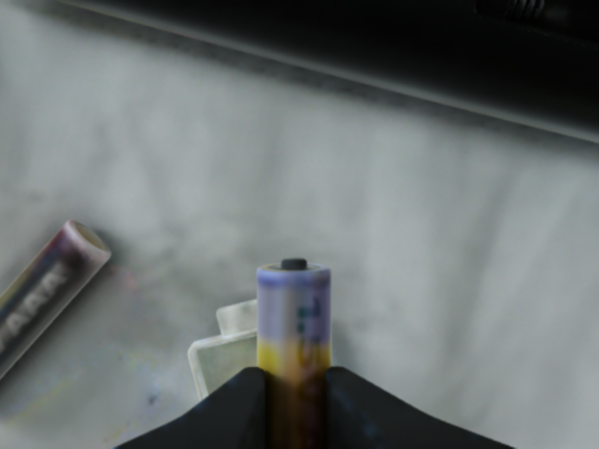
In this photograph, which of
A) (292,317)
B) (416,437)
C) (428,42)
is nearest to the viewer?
(416,437)

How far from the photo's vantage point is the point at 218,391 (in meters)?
0.083

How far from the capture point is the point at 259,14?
11.9 cm

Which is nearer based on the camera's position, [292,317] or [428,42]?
[292,317]

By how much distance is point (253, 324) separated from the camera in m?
0.138

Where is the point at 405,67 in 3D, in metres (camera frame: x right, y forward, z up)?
(0.017, 0.122, 0.026)

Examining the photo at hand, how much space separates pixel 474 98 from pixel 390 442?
0.079 meters

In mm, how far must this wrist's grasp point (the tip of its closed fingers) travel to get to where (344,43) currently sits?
58

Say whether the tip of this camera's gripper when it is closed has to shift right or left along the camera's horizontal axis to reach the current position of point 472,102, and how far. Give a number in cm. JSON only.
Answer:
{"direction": "right", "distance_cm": 3.0}

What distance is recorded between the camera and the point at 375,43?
119 mm

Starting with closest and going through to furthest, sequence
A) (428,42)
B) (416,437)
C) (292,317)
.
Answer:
(416,437) → (292,317) → (428,42)

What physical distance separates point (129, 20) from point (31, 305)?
0.180 feet

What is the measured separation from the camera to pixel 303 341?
0.098m

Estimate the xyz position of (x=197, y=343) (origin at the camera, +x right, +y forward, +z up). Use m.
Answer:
(-0.019, 0.138, -0.022)

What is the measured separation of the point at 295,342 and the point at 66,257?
0.178 feet

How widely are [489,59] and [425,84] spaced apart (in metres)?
0.012

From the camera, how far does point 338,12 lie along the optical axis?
0.383ft

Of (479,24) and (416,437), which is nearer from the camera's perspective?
(416,437)

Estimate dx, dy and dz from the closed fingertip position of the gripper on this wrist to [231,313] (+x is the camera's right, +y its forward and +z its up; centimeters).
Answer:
(-1.2, 3.2, 1.0)

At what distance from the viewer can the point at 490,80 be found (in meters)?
0.121

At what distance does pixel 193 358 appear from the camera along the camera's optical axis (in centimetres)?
13.8

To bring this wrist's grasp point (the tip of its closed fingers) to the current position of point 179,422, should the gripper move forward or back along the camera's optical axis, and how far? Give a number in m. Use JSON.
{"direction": "back", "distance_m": 0.039}

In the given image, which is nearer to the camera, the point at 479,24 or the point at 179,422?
the point at 179,422

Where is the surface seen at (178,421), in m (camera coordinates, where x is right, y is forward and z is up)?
(-0.011, 0.068, -0.018)

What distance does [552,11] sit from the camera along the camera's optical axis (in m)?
0.127

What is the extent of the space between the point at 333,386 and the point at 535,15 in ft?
0.238
